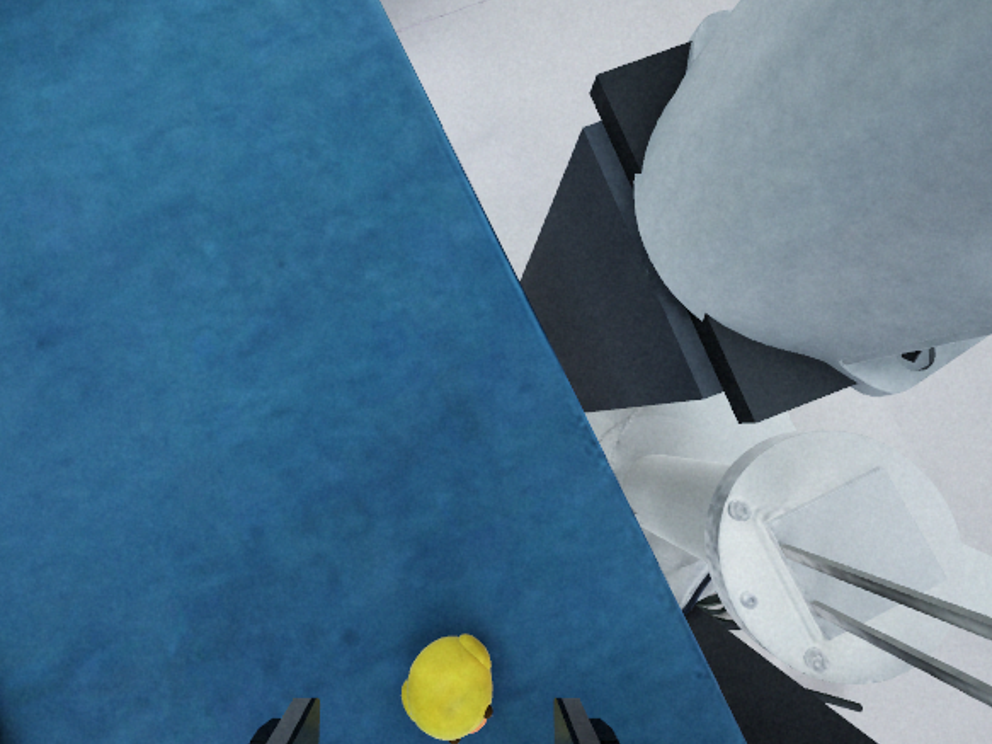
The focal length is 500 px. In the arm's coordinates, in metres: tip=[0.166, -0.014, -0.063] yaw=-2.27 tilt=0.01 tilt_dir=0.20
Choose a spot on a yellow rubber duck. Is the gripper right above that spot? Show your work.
Yellow rubber duck: pixel (438, 673)
Going straight down, the gripper lands at: (441, 673)
Gap right in the image: about -0.001 m
Gap up in the image: about 0.000 m
Image right, in the arm's axes = (cos(yaw), sin(yaw)) = (cos(-2.27), sin(-2.27)) = (-0.644, -0.765)
Image up, in the arm's axes = (-sin(yaw), cos(yaw)) = (0.765, -0.644)
Move = gap right * image right + gap up * image up = -0.001 * (-0.644, -0.765) + 0.000 * (0.765, -0.644) = (0.001, 0.001) m
New position = tip + move = (0.166, -0.014) + (0.001, 0.001) = (0.167, -0.013) m
Length of the move = sqrt(0.001^2 + 0.001^2) = 0.001 m
Lined up (within 0.02 m)? 0.001 < 0.02, so yes
